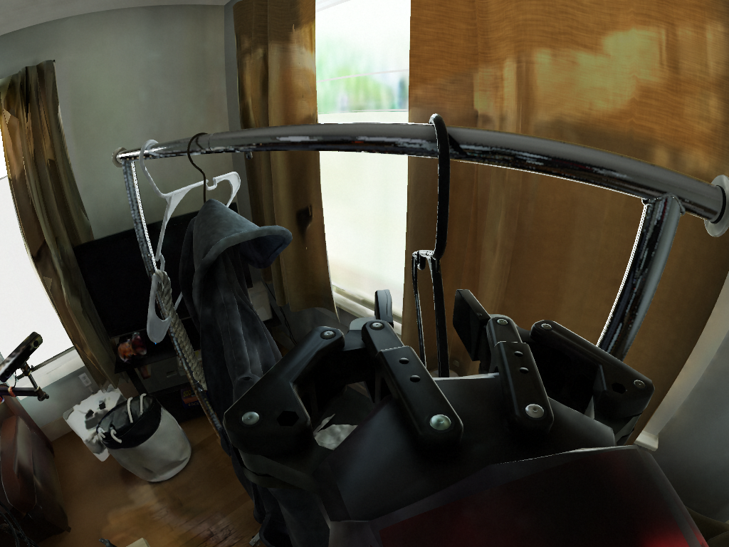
Input: Looking at this photo, what's the depth of the black hanger near [438, 289]?
Options: 0.085 m | 0.132 m | 0.206 m | 0.054 m
Output: 0.206 m
Input: Check the photo: how much farther is the laundry basket near [152, 440] than the clothes rack near [653, 238]?
Options: 2.152 m | 1.148 m
Output: 1.148 m
Input: Which is at less depth: the point at [433, 163] or the twisted rope near [177, 324]?
Options: the twisted rope near [177, 324] | the point at [433, 163]
Output: the twisted rope near [177, 324]
